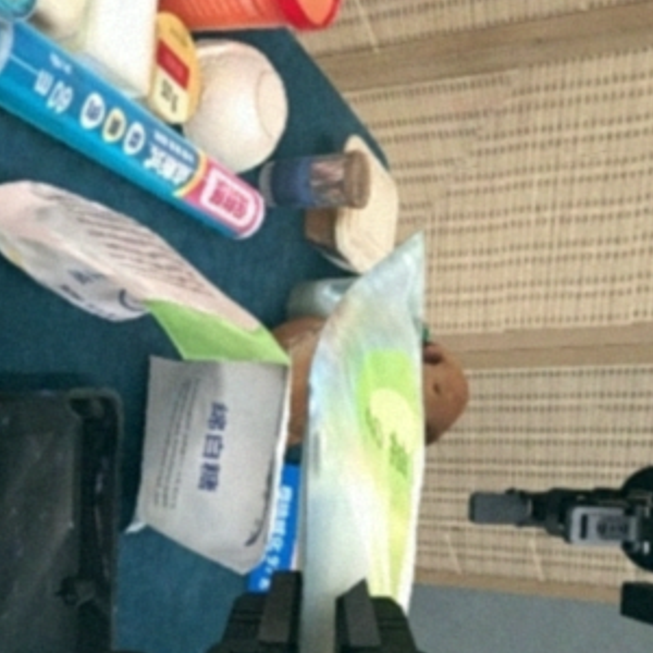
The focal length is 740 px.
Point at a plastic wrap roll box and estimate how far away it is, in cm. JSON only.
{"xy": [44, 81], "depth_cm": 39.9}
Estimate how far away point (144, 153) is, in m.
0.48
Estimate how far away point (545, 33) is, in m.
1.06
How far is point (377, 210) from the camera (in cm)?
84.8
